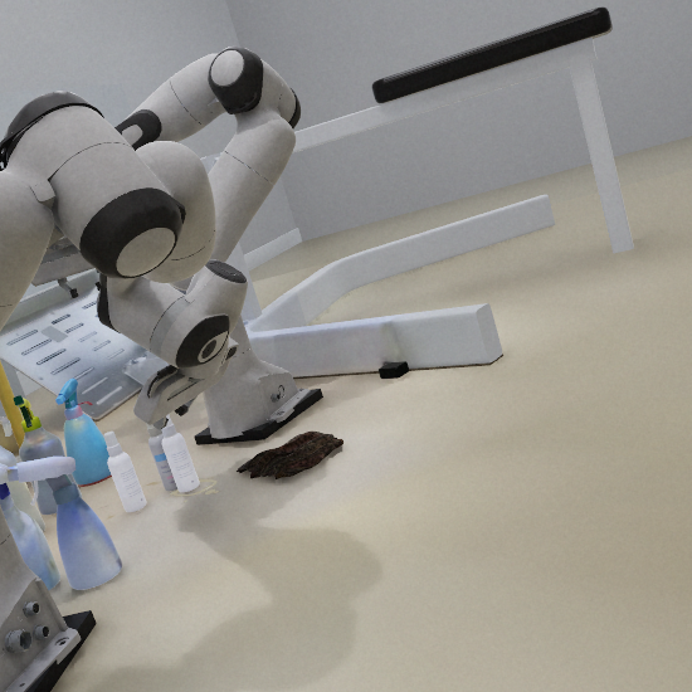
### What's the spatial distance between the blue spray bottle at [88, 544] and the small white spray bottle at [185, 476]?
A. 0.63 meters
B. 0.29 meters
B

### What's the spatial distance between the surface at [277, 408] and the surface at [151, 257]?
A. 0.85 meters
B. 1.28 meters
C. 2.85 meters
D. 1.91 meters
A

### What's the spatial distance between the surface at [53, 135] and the surface at [261, 149]?
A. 0.40 meters
B. 0.73 meters
C. 1.36 meters
B

